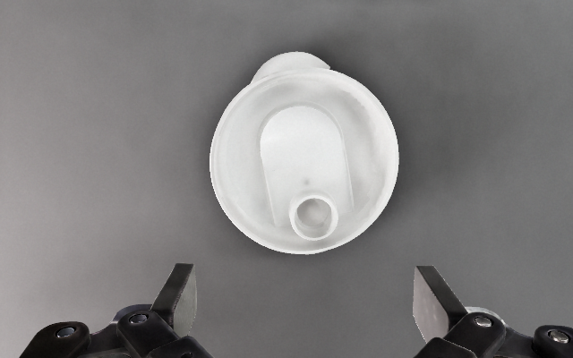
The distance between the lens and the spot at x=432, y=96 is 22 cm.
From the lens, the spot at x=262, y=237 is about 21 cm away.
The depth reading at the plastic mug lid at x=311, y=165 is 21 cm.
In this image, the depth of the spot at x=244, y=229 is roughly 21 cm.
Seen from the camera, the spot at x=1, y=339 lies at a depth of 25 cm.
